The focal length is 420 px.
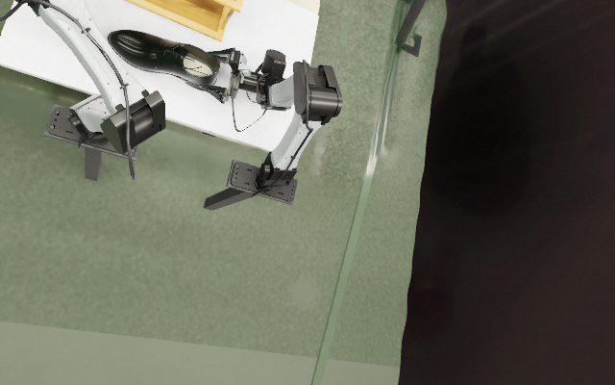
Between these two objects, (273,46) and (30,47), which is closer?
(30,47)

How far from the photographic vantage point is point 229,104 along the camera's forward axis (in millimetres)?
1248

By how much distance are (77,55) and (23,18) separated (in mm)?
541

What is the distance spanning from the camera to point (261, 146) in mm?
1279

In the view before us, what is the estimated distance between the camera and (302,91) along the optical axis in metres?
0.924

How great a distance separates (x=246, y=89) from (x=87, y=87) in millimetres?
404

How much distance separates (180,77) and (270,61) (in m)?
0.254

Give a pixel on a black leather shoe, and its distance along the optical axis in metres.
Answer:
(142, 52), 1.095 metres

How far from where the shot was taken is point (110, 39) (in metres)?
1.082

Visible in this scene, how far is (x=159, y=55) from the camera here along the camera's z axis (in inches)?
43.04

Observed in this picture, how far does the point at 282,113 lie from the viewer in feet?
4.347

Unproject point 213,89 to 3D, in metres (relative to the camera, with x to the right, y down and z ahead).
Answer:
(-0.256, -0.279, 1.158)

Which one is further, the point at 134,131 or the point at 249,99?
the point at 249,99

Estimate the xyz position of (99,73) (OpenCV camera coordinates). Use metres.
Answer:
(-0.322, -0.184, 0.657)

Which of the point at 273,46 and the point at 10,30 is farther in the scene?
the point at 273,46

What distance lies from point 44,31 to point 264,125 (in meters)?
0.606

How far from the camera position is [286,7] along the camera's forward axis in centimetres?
138.3

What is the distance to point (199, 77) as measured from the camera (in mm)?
1141
